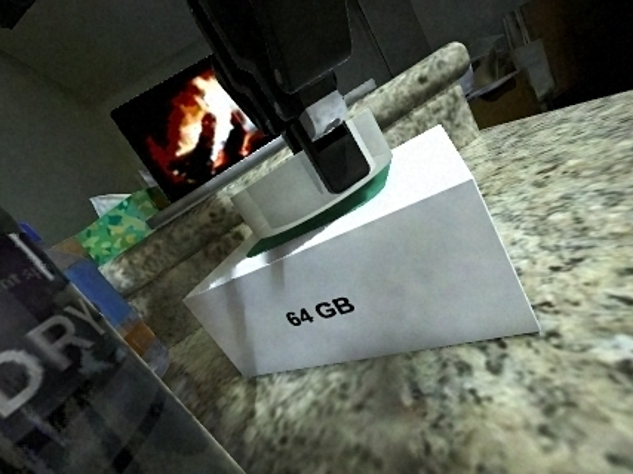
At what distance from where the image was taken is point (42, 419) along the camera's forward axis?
58mm

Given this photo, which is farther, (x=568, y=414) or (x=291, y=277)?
(x=291, y=277)

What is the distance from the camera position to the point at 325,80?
0.110 m

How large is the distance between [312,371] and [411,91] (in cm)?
32.1

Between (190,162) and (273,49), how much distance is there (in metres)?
0.468

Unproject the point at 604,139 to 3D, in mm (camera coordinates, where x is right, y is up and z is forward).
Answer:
(199, 68, 214)

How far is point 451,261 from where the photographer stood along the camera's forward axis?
0.111 meters

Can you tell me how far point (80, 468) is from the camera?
2.38 inches

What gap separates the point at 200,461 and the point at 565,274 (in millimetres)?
159

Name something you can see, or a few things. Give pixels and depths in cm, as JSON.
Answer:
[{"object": "tape roll", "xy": [288, 208], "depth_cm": 14.1}]

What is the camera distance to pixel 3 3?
127 mm

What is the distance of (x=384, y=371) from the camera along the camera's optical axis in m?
0.136

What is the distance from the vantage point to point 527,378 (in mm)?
103

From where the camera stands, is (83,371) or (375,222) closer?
(83,371)

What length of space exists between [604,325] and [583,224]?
0.069 m

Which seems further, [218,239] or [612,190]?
[218,239]

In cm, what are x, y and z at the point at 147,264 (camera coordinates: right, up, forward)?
(-17.7, -2.8, 28.5)

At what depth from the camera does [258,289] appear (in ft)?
0.480
